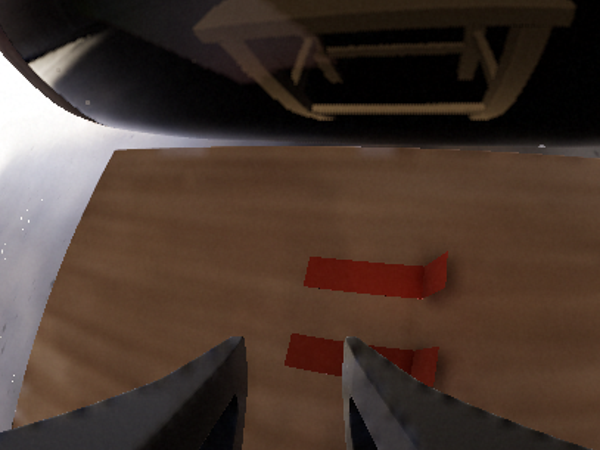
How big is the depth gap between the point at column 92, row 188 and the point at column 24, row 53? I need it in cm.
Compared with the point at column 24, row 53, the point at column 92, row 188 is farther from the lens by 70.6 cm.
Camera-to-point at column 572, row 202 range? I need it in cm.
The point at column 572, row 202 sits 15.6 cm from the camera.
What is the distance between the camera and the point at column 473, row 53? I need it in cm.
The point at column 473, row 53 appears at a camera distance of 21.0 cm.
Which one's further back, the point at column 50, row 83 or the point at column 154, row 275?
Seen from the camera, of the point at column 50, row 83 and the point at column 154, row 275 the further one is the point at column 50, row 83.
Report the depth value at the point at column 441, row 152. I need it in cm.
The depth of the point at column 441, row 152 is 19.2 cm.
